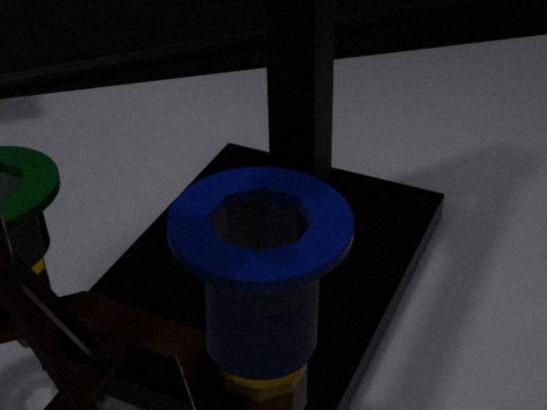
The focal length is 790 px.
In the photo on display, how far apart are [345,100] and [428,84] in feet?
0.173

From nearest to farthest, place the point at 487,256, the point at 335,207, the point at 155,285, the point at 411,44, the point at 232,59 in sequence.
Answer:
1. the point at 335,207
2. the point at 155,285
3. the point at 487,256
4. the point at 232,59
5. the point at 411,44

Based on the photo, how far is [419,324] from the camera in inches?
12.16

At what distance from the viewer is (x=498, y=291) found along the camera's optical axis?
322 mm

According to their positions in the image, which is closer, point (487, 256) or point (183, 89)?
point (487, 256)

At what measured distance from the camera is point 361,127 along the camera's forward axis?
42.8 cm

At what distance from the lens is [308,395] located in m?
0.265

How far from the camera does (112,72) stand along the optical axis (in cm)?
75.3

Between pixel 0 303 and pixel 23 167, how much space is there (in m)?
0.042

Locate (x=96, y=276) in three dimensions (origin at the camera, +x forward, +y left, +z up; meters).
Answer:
(0.336, 0.076, -0.030)

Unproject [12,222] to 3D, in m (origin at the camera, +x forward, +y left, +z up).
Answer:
(0.212, 0.070, -0.005)

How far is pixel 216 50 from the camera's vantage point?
77.7 cm

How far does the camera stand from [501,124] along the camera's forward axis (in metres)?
0.427

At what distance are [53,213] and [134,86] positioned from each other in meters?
0.126

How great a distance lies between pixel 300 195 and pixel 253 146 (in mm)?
225

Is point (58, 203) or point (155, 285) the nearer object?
point (155, 285)

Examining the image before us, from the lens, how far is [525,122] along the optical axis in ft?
1.403

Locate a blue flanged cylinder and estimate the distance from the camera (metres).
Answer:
(261, 268), 0.170 metres
